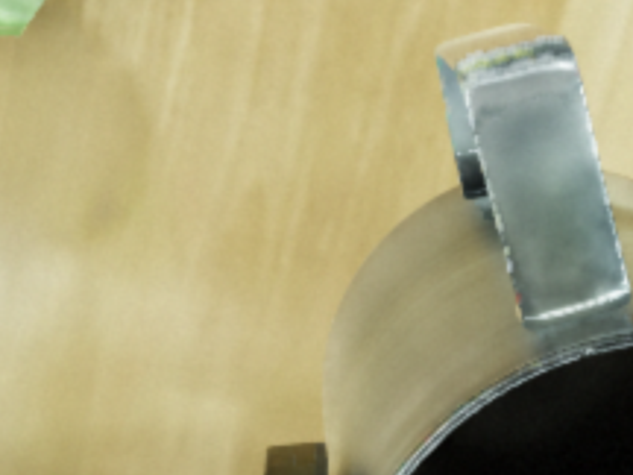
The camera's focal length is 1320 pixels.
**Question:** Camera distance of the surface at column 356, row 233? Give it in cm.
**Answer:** 31.7 centimetres

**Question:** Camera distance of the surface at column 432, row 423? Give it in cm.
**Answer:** 13.0 centimetres

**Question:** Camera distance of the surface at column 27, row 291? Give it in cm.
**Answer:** 32.0 centimetres

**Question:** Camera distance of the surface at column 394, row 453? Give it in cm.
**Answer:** 13.4 centimetres

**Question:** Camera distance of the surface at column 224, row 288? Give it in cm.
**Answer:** 32.0 centimetres

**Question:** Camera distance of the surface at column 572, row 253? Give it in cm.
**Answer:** 12.8 centimetres

